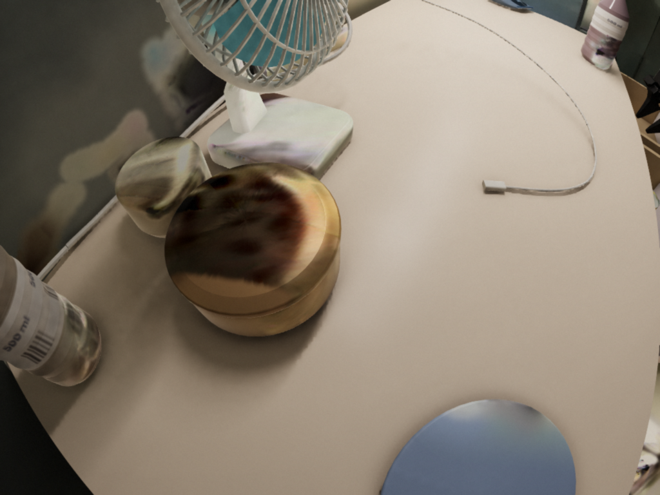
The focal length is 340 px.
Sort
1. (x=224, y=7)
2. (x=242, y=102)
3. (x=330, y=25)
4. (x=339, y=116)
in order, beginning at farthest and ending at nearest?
(x=339, y=116)
(x=242, y=102)
(x=330, y=25)
(x=224, y=7)

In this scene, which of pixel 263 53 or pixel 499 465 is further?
pixel 263 53

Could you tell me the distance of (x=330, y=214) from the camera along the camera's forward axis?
0.724 ft

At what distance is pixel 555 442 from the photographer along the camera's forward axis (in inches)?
6.35

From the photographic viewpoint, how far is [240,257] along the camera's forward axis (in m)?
0.20

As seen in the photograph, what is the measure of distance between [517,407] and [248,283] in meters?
0.19

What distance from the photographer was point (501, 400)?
18.2 cm

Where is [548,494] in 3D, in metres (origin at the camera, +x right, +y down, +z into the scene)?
(0.138, 0.156, 0.142)

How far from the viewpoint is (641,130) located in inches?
22.90

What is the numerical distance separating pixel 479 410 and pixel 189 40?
27.1cm

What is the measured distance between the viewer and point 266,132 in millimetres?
310

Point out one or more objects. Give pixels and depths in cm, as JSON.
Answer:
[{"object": "white desk fan", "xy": [313, 149], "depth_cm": 29.3}, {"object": "round tin", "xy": [265, 231], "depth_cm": 21.1}, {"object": "white charging cable", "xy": [490, 184], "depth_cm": 28.8}, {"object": "drink bottle", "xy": [610, 36], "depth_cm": 41.0}]

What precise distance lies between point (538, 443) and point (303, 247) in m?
0.20

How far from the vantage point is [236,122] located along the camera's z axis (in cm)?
30.3

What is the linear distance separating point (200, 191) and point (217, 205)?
2.3cm

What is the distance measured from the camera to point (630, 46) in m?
0.96

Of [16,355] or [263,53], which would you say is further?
[263,53]

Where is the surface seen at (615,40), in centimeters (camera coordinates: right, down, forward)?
(56.5, -40.8, 41.0)
